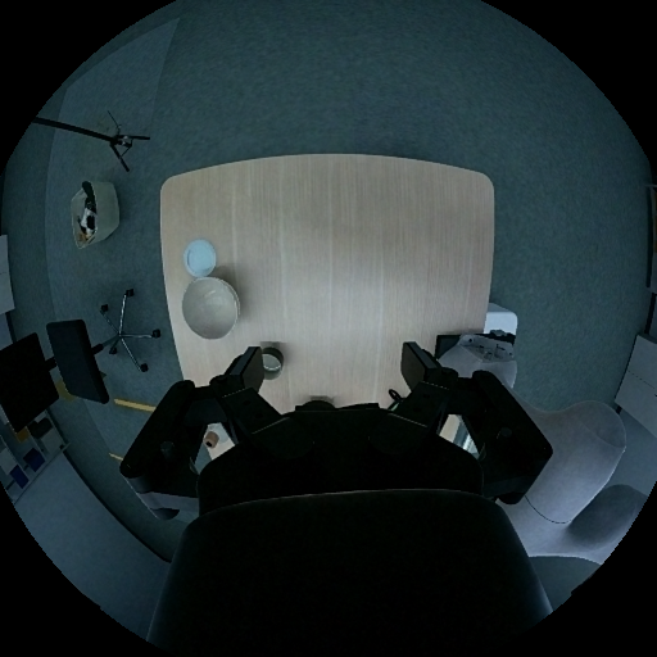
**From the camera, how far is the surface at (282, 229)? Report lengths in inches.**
16.5

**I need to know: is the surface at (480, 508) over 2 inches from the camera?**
no

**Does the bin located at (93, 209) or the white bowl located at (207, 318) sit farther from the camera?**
bin

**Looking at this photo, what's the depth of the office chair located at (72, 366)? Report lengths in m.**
0.788

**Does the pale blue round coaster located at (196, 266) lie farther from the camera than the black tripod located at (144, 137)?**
no

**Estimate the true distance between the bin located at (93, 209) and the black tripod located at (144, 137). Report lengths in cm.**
52.7

